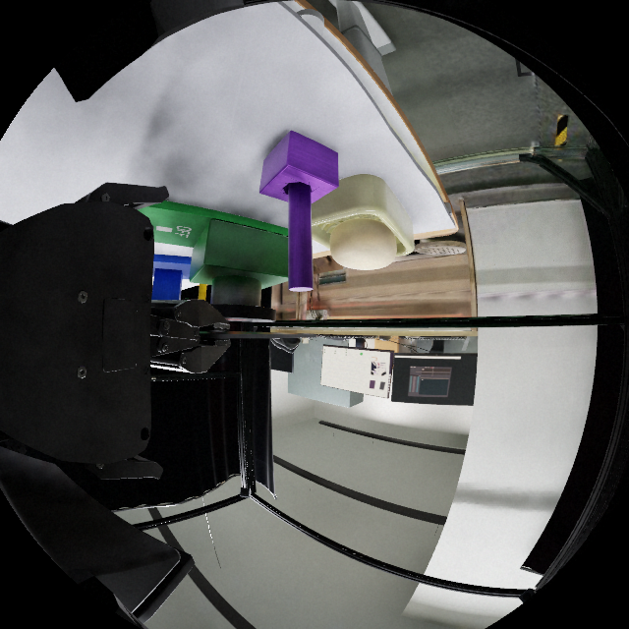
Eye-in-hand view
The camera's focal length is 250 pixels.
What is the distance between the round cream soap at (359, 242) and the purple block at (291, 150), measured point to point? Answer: The distance from the round cream soap at (359, 242) to the purple block at (291, 150) is 102 mm.
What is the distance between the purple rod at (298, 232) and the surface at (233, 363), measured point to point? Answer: The distance from the purple rod at (298, 232) to the surface at (233, 363) is 1968 mm.
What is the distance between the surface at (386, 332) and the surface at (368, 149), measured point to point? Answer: The distance from the surface at (386, 332) to the surface at (368, 149) is 1249 mm.
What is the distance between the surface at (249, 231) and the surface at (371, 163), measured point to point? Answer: The distance from the surface at (249, 231) to the surface at (371, 163) is 153 mm.
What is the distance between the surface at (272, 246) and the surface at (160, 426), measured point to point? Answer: The distance from the surface at (272, 246) to the surface at (160, 426) is 1606 mm.
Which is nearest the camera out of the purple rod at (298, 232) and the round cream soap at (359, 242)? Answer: For the purple rod at (298, 232) versus the round cream soap at (359, 242), closer to the camera is the purple rod.
